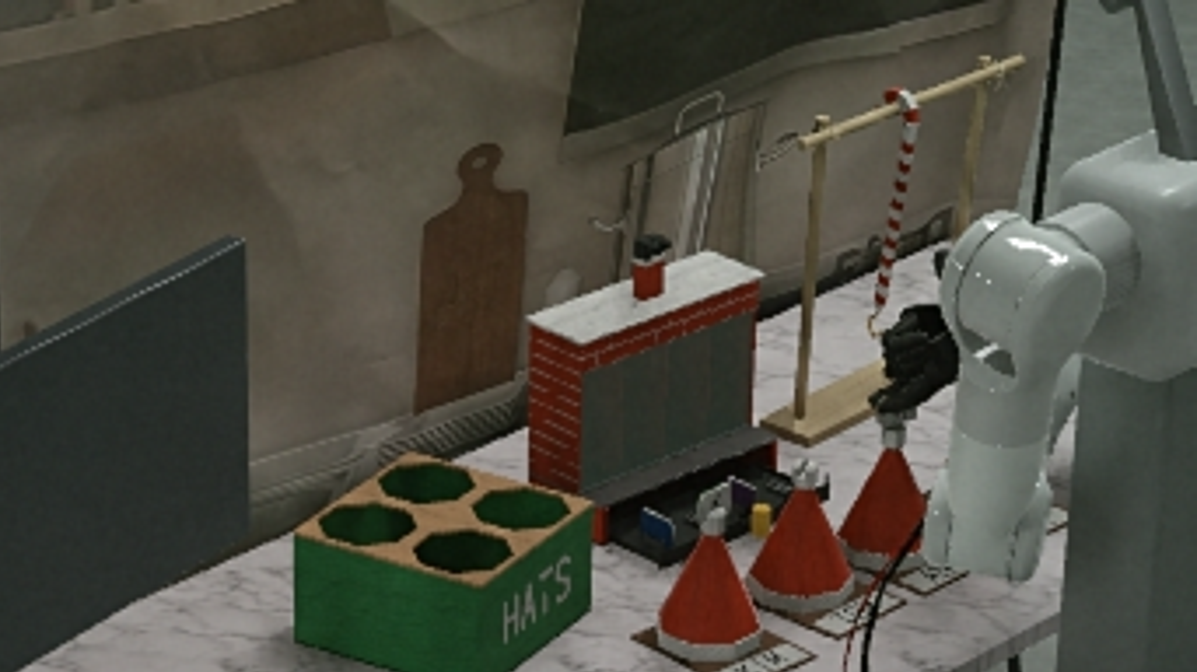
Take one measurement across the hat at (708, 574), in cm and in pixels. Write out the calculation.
Actual size ≈ 15.0 cm
Edges: (708, 515), (708, 661)
Size in the image = 661 − 515 = 146 px
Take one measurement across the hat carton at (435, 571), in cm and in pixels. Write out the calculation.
Actual size ≈ 33.0 cm
Edges: (294, 533), (587, 613)
Size in the image = √((587 − 294)² + (613 − 533)²) = 304 px
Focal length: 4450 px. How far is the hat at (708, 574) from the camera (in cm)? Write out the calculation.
Depth = focal length × actual size / size in the image = 4450 × 15.0 / 146 = 457.2 cm
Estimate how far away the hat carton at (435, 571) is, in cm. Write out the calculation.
Depth = focal length × actual size / size in the image = 4450 × 33.0 / 304 = 483.1 cm
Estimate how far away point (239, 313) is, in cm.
406.2
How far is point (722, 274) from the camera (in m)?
4.84
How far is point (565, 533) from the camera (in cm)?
454.6
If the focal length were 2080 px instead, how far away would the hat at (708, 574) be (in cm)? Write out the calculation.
Depth = focal length × actual size / size in the image = 2080 × 15.0 / 146 = 213.7 cm
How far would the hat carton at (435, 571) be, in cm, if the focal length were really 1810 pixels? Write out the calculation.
Depth = focal length × actual size / size in the image = 1810 × 33.0 / 304 = 196.5 cm
